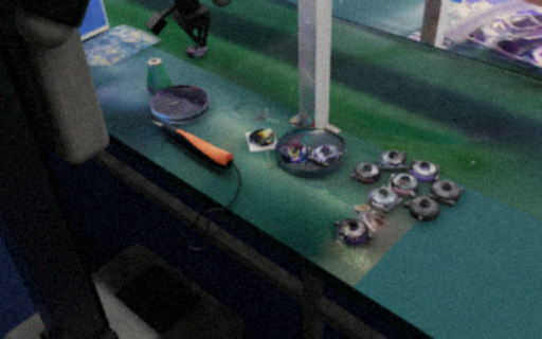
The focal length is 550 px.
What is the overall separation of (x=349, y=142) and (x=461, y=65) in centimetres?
43.1

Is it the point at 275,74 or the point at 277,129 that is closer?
the point at 277,129

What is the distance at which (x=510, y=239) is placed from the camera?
0.885 meters

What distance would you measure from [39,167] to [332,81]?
67.7cm

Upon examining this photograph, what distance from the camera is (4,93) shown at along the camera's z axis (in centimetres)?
90.3

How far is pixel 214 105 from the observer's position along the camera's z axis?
1243 millimetres

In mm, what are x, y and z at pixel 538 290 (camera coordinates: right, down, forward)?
(390, 177, 804)

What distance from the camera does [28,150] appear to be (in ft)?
3.204

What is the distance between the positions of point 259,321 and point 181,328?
0.322 meters

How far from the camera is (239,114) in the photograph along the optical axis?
1208 mm

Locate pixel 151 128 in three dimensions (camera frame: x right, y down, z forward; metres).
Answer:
(-0.255, -0.087, 1.180)

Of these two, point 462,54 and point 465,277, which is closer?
point 465,277

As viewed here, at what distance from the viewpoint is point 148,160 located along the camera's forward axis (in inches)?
43.32

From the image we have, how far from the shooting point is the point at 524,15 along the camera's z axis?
1.403 metres

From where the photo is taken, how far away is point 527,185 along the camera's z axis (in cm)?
98.6

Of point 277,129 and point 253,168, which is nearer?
point 253,168

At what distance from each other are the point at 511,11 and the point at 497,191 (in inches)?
26.63
